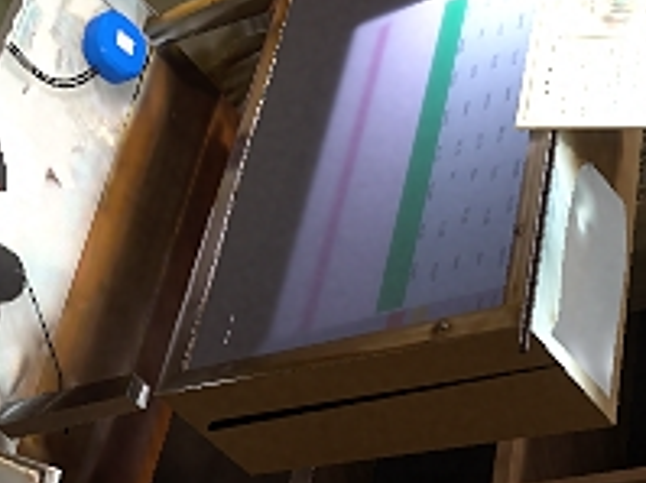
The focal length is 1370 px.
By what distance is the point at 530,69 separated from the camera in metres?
1.13

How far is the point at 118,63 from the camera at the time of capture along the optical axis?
1474 millimetres

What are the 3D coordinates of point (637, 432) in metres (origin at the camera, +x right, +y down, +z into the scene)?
(0.514, 0.315, 2.298)

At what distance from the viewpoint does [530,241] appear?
1.03 metres

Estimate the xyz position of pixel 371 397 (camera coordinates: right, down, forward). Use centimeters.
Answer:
(3.8, 12.4, 109.7)

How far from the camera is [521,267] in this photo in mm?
1016

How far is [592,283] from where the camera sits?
1.07 metres

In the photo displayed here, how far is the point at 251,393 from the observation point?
1.14m

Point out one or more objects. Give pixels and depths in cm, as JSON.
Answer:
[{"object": "boxy monitor", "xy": [381, 306], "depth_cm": 108.4}]

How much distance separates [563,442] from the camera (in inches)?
83.39

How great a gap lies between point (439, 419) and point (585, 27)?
1.120 ft

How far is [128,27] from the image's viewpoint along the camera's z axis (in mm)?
1503
